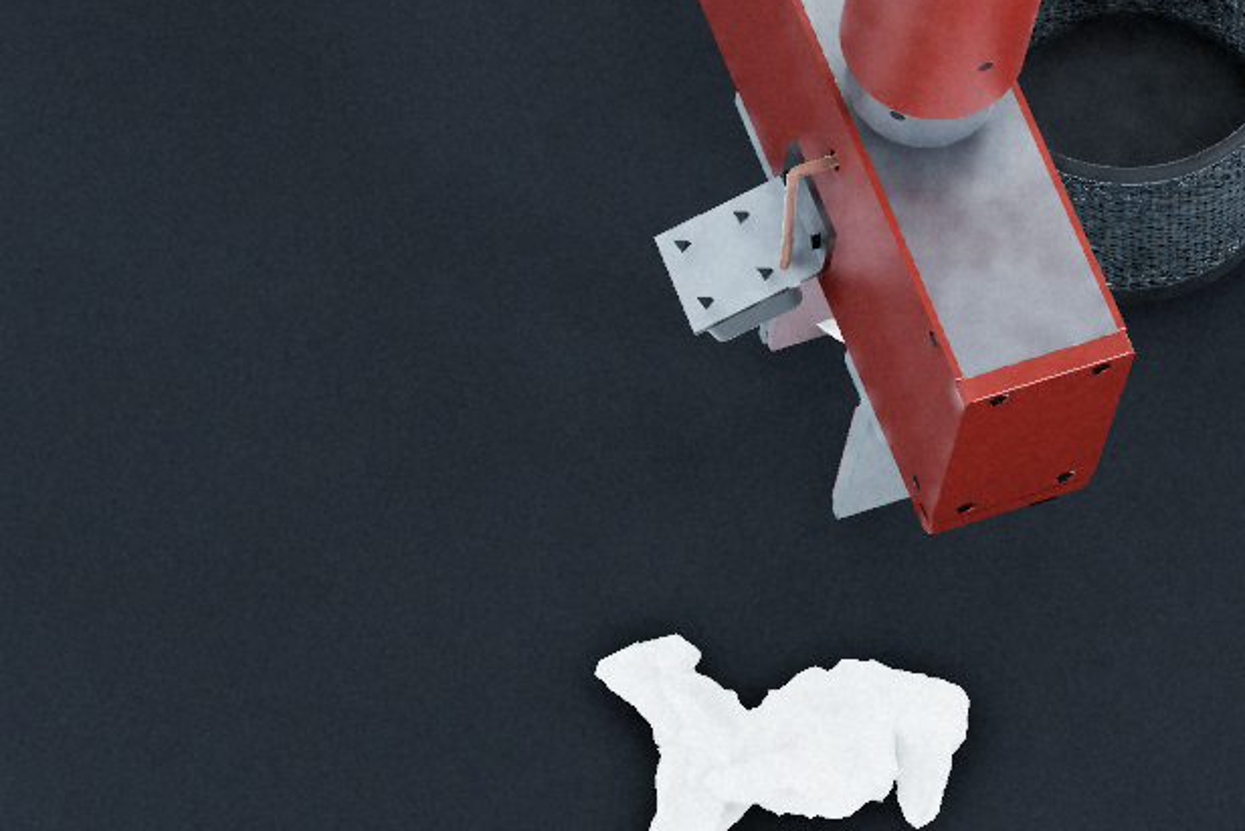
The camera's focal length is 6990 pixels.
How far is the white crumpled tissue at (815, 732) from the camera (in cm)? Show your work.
Actual size ≈ 8.0 cm
Opposite edges: (653, 732), (965, 732)
Size in pixels = 965 - 653 = 312 px
Depth = focal length × actual size / size in pixels = 6990 × 8.0 / 312 = 179.2 cm
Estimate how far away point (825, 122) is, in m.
1.64
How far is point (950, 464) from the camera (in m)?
1.62
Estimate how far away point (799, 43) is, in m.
1.64
